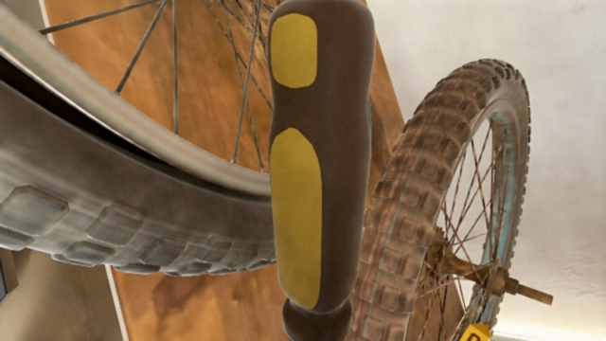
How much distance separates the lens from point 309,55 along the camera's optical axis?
0.144 feet

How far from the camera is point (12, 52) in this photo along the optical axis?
0.256ft

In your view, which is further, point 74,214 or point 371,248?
point 371,248

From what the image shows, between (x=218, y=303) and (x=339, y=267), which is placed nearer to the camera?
(x=339, y=267)

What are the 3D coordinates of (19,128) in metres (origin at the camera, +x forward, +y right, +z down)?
(0.074, -0.073, -0.011)

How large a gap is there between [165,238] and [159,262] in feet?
0.04

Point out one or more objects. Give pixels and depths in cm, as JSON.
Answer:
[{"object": "blue rim wheel", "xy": [387, 305], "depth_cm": 17.5}, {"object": "silver wheel", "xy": [92, 106], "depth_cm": 9.3}, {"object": "small yellow box", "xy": [474, 333], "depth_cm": 29.0}]

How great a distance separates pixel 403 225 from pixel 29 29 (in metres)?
0.19

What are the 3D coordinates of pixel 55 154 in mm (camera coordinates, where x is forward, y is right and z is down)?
(78, -68, -4)

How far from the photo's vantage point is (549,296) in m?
0.30

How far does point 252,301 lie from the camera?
266 millimetres

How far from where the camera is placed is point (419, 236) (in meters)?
0.18

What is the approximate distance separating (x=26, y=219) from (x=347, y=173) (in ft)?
0.29

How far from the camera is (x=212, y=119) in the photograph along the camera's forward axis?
0.925 feet

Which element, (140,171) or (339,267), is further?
(140,171)

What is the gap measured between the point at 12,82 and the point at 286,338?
0.28 m

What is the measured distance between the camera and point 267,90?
13.28 inches

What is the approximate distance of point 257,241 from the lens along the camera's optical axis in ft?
0.46
